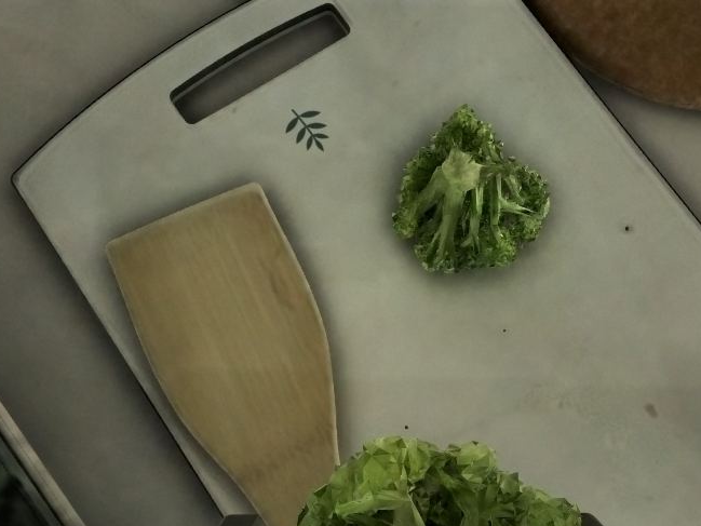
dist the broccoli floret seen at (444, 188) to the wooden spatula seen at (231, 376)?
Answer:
10.1 cm
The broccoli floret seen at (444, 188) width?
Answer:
5.3 cm
